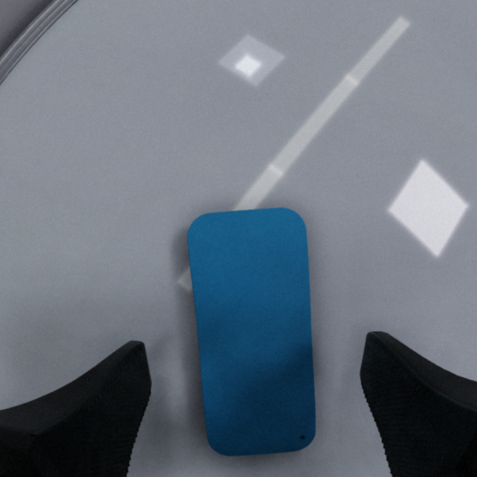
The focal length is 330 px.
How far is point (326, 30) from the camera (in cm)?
14.4
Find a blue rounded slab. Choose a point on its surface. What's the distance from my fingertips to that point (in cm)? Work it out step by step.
Where the fingertips would meet: at (255, 357), depth: about 11.9 cm
Blue rounded slab: at (263, 299), depth: about 13.2 cm
Ahead = object depth - fingertip depth = 13.2 - 11.9 = 1.3 cm
Right of the fingertips: about 0.4 cm
Down from the fingertips: about -2.1 cm
Distance = sqrt(ahead^2 + right^2 + down^2) = sqrt(1.3^2 + 0.4^2 + (-2.1)^2) = 2.5 cm
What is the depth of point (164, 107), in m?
0.148
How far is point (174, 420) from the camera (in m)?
0.152
